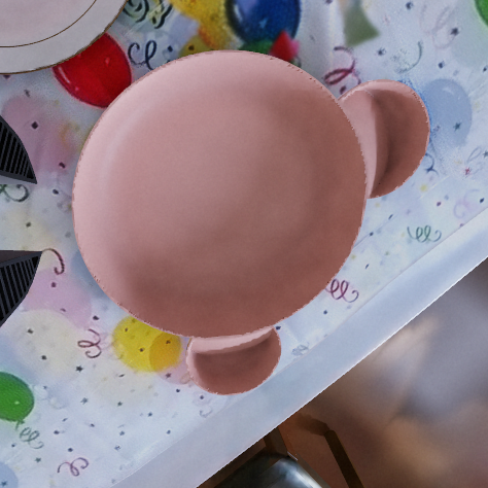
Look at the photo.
(1) How far apart are the fingertips and the pink bear shaped plate at <225, 199>? Reply in plain English.
Solution: The gap from the gripper tips to the pink bear shaped plate at <225, 199> is around 0.159 metres.
(2) how far forward along the gripper's axis is the spot at <48, 53> relative to the finger tips
Reply in plain English.
Solution: The spot at <48, 53> lies ahead of the gripper tips, along the gripper axis, by 0.074 metres.
(3) Relative to the gripper, is the spot at <320, 99> on the left? Answer yes or no.
Solution: No
